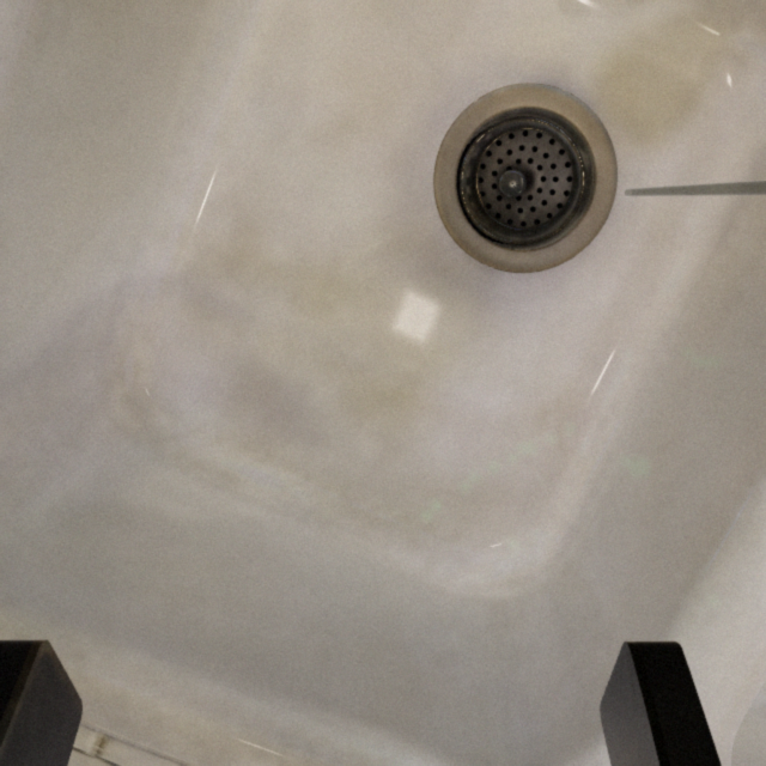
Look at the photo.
**Question:** Would a move to the left bring the gripper in line with the sink drain strainer at (x=521, y=181)?
(a) Yes
(b) No
**Answer:** b

**Question:** What's the lateral misalignment of the spot at (x=555, y=151) relative to the jaws?
(a) right: 4.8 inches
(b) left: 4.8 inches
**Answer:** a

**Question:** The spot at (x=560, y=98) is on the left or the right of the end effector?
(a) right
(b) left
**Answer:** a

**Question:** How far forward must the end effector still travel before its fingertips draw level with the sink drain strainer at (x=521, y=181)?
(a) 9.9 inches
(b) 6.1 inches
(c) 15.8 inches
**Answer:** c

**Question:** Compute the distance from the fingertips to the spot at (x=504, y=87).
(a) 64.3 inches
(b) 16.4 inches
(c) 8.3 inches
(d) 32.4 inches
**Answer:** b

